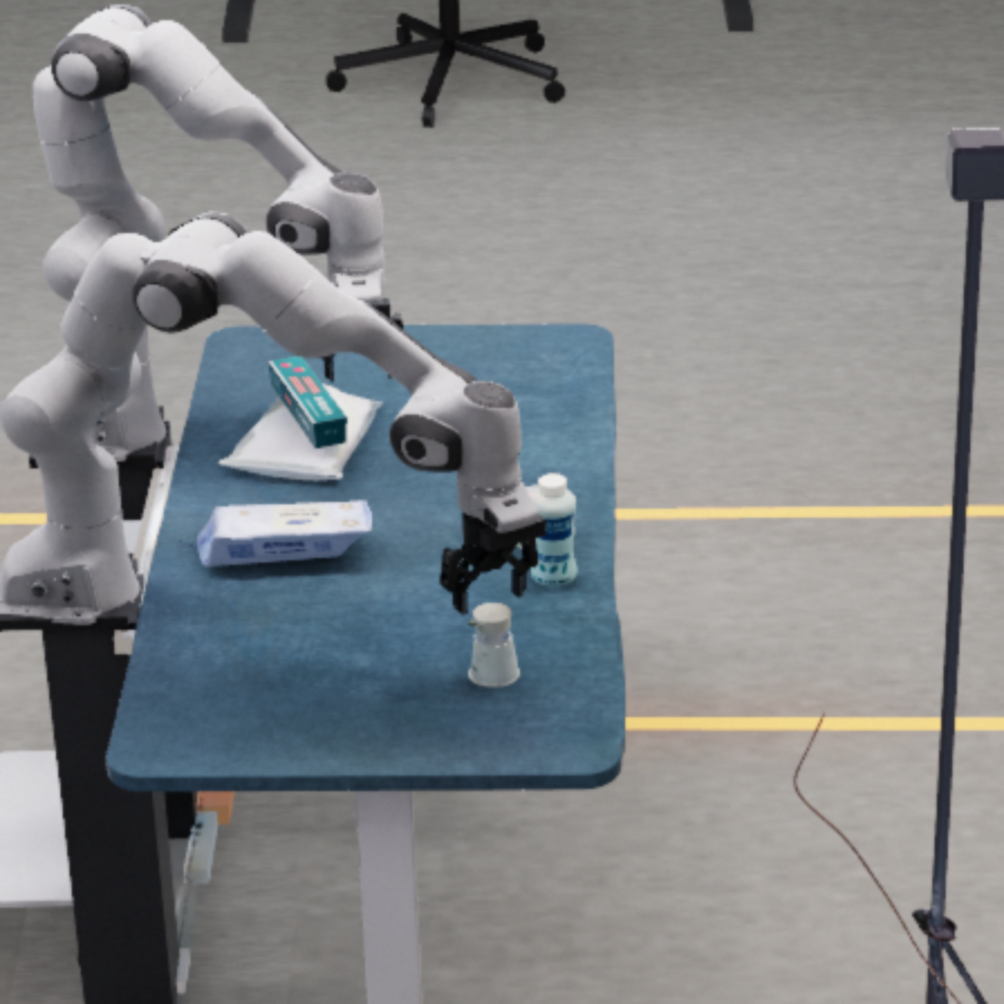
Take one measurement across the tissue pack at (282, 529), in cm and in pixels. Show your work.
Actual span ≈ 8.7 cm
Edge pixels: (281, 504), (285, 559)
Span in pixels = √((285 − 281)² + (559 − 504)²) = 55 px
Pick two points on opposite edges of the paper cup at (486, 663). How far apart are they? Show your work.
Actual span ≈ 6.7 cm
Edge pixels: (470, 666), (517, 660)
Span in pixels = √((517 − 470)² + (666 − 660)²) = 47 px
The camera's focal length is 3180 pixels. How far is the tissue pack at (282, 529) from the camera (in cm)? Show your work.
Depth = focal length × actual span / span in pixels = 3180 × 8.7 / 55 = 503.0 cm
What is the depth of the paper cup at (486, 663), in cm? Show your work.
Depth = focal length × actual span / span in pixels = 3180 × 6.7 / 47 = 453.3 cm
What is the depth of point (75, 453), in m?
4.551
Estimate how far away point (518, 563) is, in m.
4.468
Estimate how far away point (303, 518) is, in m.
4.823
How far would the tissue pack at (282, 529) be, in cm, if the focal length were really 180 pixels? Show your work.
Depth = focal length × actual span / span in pixels = 180 × 8.7 / 55 = 28.5 cm
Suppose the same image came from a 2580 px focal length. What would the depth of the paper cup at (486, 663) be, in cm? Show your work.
Depth = focal length × actual span / span in pixels = 2580 × 6.7 / 47 = 367.8 cm
